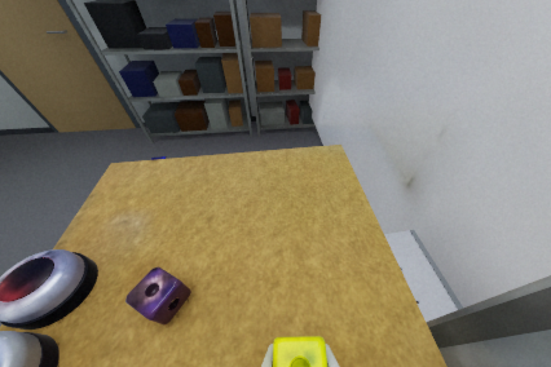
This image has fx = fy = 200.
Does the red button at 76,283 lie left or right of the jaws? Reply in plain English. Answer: Relative to my fingers, the red button at 76,283 is on my left.
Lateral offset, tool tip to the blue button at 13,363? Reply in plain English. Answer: Taken left-right from the claw, the blue button at 13,363 is located 8.3in to the left.
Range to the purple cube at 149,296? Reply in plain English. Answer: From the lens, the purple cube at 149,296 is about 7.3in away.
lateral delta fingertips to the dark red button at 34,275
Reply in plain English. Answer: Measured sideways from the fingers, the position of the dark red button at 34,275 is 9.6in to the left.
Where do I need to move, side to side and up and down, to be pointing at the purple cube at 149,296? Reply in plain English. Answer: Centering the claw on the purple cube at 149,296 means moving it 5.4in to the left and 0.9in up.
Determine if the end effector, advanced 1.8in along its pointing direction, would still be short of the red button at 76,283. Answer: yes
